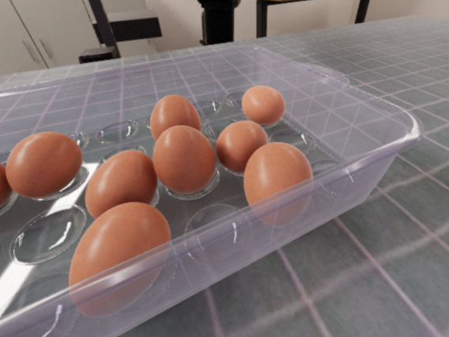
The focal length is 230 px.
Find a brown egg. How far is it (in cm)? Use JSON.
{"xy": [36, 155], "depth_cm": 15.5}
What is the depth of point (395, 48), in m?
0.458
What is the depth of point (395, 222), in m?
0.154
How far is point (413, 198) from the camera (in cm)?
16.9
